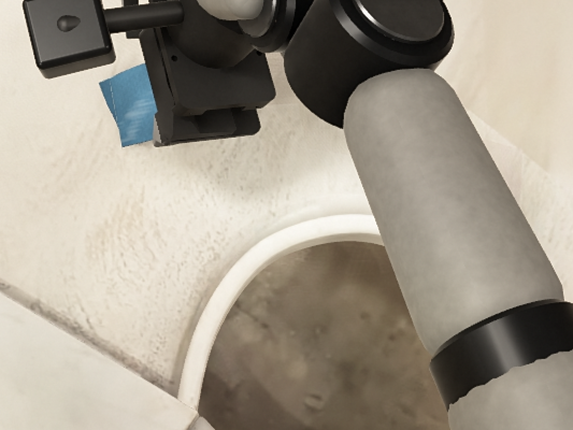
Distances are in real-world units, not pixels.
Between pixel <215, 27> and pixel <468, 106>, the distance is 249 mm.
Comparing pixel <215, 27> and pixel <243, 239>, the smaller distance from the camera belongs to pixel <215, 27>.
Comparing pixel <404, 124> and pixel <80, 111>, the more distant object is pixel <80, 111>.
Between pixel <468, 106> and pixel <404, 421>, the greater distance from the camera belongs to pixel <404, 421>.
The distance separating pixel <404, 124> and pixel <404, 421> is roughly 1152 mm.
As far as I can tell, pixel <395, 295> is 1550 mm from the camera.
